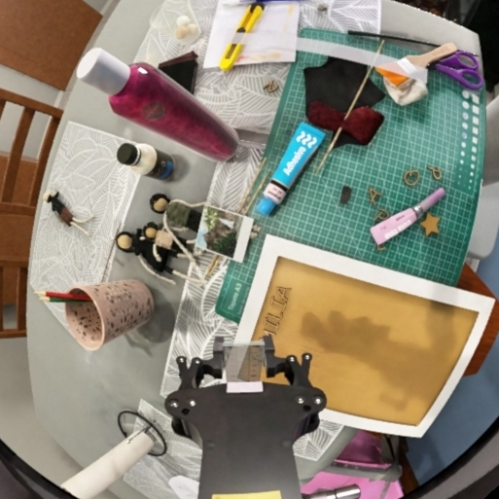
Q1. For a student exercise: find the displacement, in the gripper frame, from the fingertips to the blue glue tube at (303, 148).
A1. 3.1 in to the right, 6.1 in up and 6.3 in forward

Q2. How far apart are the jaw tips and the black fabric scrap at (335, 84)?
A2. about 13.0 in

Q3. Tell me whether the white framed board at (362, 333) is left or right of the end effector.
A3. right

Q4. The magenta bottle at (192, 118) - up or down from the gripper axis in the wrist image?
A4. up

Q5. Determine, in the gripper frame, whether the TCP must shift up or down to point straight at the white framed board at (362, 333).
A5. down

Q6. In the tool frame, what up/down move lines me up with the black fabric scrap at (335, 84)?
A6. 9.8 in up

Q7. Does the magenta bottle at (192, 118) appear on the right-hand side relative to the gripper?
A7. no

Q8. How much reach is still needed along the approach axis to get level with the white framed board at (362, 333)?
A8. about 3.3 in

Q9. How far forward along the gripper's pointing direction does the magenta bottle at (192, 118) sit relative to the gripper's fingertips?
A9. about 3.9 in

